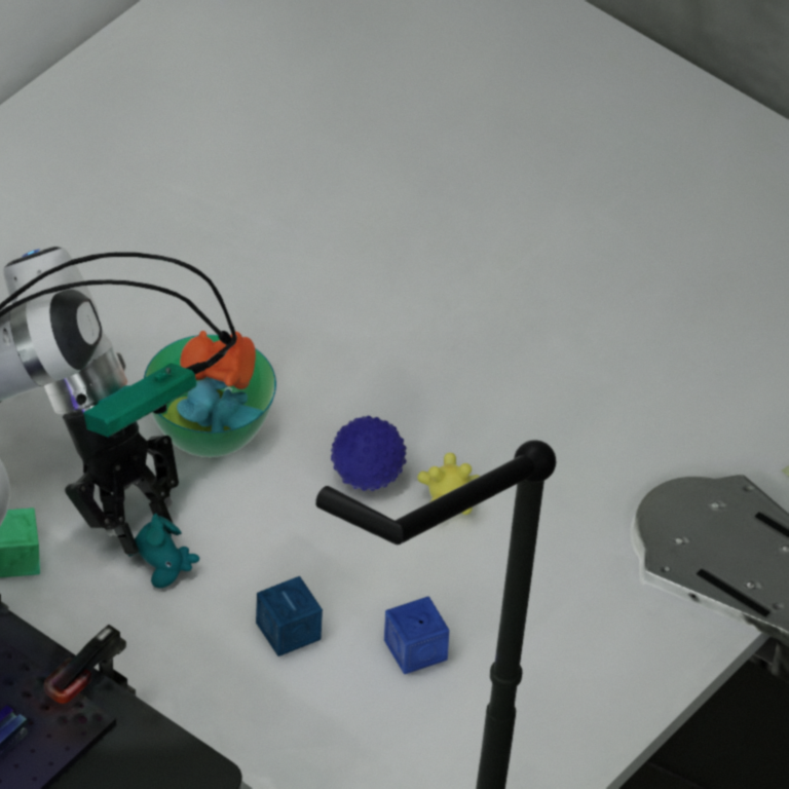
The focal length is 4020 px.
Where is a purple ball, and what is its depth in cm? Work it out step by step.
Pixel: (358, 459)
Edges: (348, 424), (389, 483)
Span in the image = √((389 − 348)² + (483 − 424)²) = 72 px
Physical span ≈ 8.1 cm
Depth = focal length × physical span ÷ span in the image = 4020 × 8.1 ÷ 72 = 452.2 cm
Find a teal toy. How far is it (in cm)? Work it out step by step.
Pixel: (166, 573)
Edges: (143, 526), (178, 574)
Span in the image = √((178 − 143)² + (574 − 526)²) = 59 px
Physical span ≈ 6.6 cm
Depth = focal length × physical span ÷ span in the image = 4020 × 6.6 ÷ 59 = 449.7 cm
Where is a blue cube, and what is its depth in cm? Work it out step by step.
Pixel: (417, 641)
Edges: (406, 603), (427, 666)
Span in the image = √((427 − 406)² + (666 − 603)²) = 66 px
Physical span ≈ 7.4 cm
Depth = focal length × physical span ÷ span in the image = 4020 × 7.4 ÷ 66 = 450.7 cm
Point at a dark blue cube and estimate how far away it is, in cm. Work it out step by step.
Pixel: (295, 603)
Edges: (276, 584), (301, 647)
Span in the image = √((301 − 276)² + (647 − 584)²) = 68 px
Physical span ≈ 7.4 cm
Depth = focal length × physical span ÷ span in the image = 4020 × 7.4 ÷ 68 = 437.5 cm
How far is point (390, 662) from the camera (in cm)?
441.5
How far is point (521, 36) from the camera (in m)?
5.090
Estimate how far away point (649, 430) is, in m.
4.647
